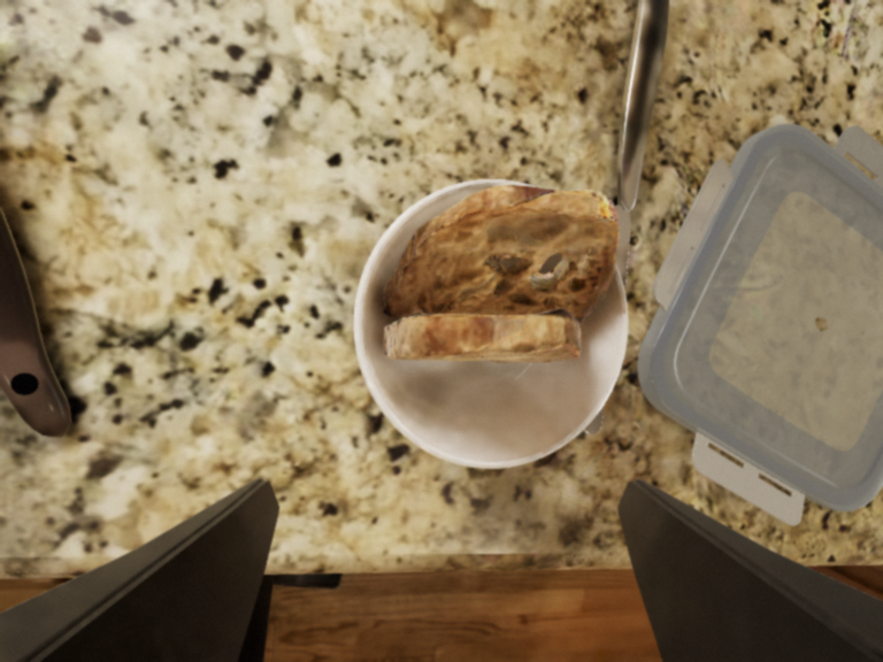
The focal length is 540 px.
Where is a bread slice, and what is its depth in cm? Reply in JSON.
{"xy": [444, 336], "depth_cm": 15.6}
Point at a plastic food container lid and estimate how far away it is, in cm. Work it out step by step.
Pixel: (824, 259)
Edges: (759, 132), (759, 507)
Size in the image = 507 - 132 = 375 px
Real size: about 19.6 cm
Distance from the camera = focal length * real size / size in the image = 540 * 19.6 / 375 = 28.2 cm
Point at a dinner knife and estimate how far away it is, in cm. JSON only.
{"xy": [650, 30], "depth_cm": 26.2}
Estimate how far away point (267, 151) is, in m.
0.231
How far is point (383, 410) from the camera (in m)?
0.189
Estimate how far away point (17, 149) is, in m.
0.209
